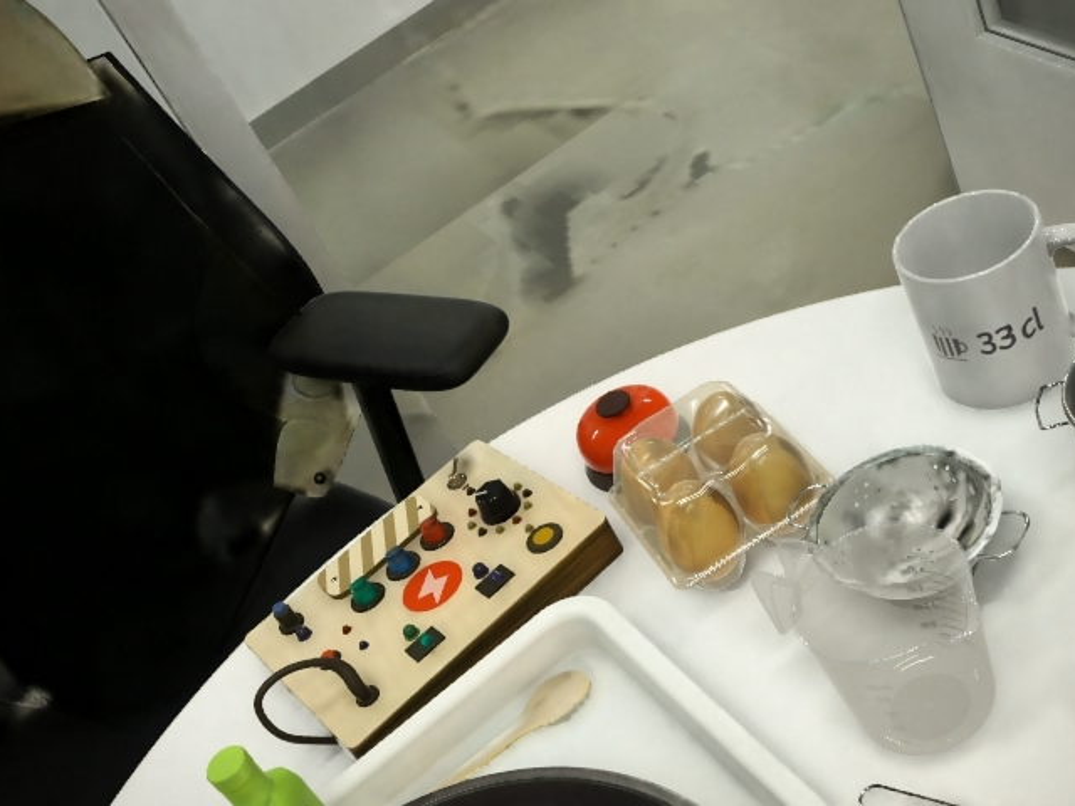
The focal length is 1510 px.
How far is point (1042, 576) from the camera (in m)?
0.75
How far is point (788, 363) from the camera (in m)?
0.96
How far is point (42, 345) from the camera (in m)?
1.38
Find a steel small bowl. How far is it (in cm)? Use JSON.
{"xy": [953, 518], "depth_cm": 78.6}
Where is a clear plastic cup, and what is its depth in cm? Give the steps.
Location: (921, 618)
Endpoints: (853, 530), (896, 751)
Apparent size = sqrt((896 - 853)^2 + (751 - 530)^2) = 225 px
Physical size ≈ 10.2 cm
Depth = focal length * physical size / apparent size = 1510 * 10.2 / 225 = 68.5 cm
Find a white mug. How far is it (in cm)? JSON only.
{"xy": [956, 303], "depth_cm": 80.5}
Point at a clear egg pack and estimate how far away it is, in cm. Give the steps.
Location: (686, 476)
Endpoints: (639, 542), (787, 429)
Apparent size = sqrt((787 - 639)^2 + (542 - 429)^2) = 186 px
Physical size ≈ 10.5 cm
Depth = focal length * physical size / apparent size = 1510 * 10.5 / 186 = 85.2 cm
